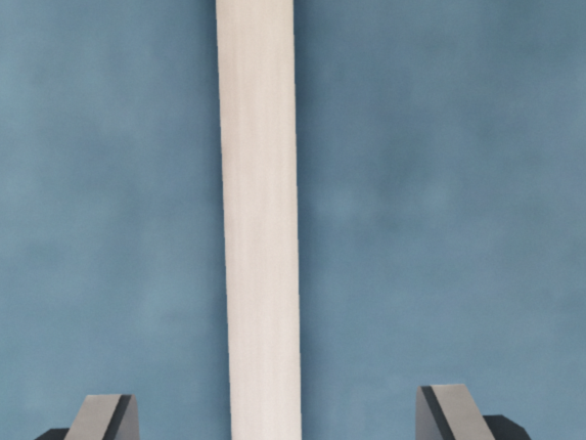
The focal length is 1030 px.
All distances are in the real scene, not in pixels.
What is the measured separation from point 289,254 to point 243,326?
17 mm

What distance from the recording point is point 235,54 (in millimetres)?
194

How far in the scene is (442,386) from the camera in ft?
0.489

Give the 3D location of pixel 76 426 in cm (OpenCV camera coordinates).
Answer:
(-2.9, 2.8, 13.8)

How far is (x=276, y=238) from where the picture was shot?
20.2 centimetres

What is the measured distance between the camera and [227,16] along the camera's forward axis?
0.194 m

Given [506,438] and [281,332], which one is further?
[281,332]

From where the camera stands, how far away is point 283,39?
0.195 metres

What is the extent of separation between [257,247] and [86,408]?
0.214ft

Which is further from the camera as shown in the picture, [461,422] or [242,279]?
[242,279]

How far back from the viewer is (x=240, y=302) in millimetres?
205

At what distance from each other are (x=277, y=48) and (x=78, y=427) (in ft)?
0.285

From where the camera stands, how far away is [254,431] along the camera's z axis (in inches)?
8.28

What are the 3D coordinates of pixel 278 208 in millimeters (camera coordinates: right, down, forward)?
(-3, -2, 201)

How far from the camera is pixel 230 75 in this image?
19.6 cm

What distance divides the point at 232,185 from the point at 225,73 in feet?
0.071

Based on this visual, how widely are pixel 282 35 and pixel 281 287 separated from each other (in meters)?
0.049

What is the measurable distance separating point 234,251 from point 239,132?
0.024 meters

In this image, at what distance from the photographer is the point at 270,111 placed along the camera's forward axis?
196 mm

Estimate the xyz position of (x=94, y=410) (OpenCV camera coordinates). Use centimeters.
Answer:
(-2.8, 2.7, 14.3)

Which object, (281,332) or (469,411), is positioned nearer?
(469,411)
